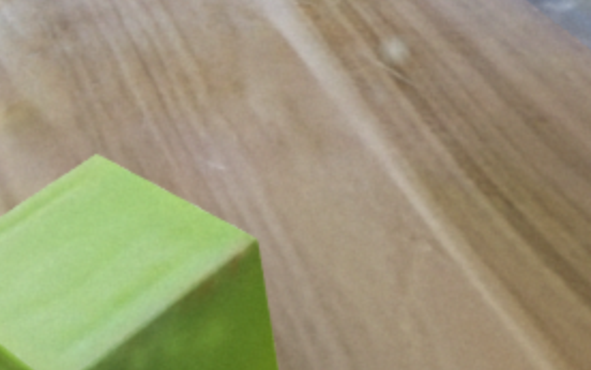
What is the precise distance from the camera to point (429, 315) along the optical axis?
29.7 cm

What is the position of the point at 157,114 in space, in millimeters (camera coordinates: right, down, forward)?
(-46, -24, 392)

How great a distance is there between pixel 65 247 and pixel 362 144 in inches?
5.33

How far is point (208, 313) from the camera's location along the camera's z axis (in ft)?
0.78

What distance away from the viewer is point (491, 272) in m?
0.31

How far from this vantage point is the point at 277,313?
0.30 metres

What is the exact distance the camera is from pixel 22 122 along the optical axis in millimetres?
399

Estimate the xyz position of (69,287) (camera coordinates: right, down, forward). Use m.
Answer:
(-0.046, 0.021, 0.237)

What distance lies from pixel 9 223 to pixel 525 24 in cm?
21.5

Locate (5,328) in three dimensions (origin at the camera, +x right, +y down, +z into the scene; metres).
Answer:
(-0.057, 0.028, 0.229)

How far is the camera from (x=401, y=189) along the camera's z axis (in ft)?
1.12

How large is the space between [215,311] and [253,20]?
21.6 cm

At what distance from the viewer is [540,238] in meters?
0.32

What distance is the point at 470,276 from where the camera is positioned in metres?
0.31

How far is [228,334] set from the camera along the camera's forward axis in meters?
0.24

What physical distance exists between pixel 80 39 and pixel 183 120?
8.0 cm

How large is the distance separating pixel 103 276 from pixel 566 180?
15.1cm
